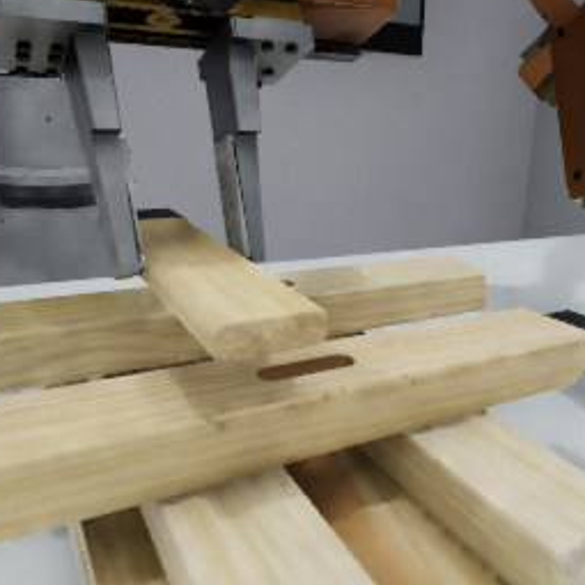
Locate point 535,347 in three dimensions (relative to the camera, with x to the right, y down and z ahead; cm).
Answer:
(8.2, 1.9, 20.5)

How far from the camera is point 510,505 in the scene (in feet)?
0.518

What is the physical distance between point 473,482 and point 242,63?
142mm

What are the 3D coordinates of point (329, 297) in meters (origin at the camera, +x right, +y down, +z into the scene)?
(0.016, 0.002, 0.262)

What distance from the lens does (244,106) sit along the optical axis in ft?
0.666

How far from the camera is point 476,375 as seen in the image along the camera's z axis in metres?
0.197

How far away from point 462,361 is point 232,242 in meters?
0.082

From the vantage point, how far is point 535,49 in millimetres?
659

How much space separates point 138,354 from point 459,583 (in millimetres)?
133

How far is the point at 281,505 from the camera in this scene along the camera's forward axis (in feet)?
0.534

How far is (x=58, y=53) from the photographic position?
196mm

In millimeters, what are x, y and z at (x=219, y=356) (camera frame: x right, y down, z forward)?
(-15, 14, 146)

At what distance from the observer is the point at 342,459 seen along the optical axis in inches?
8.68

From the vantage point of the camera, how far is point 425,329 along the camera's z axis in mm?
219

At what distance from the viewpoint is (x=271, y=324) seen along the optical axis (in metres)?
0.148

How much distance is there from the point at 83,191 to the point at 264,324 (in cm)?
70.2
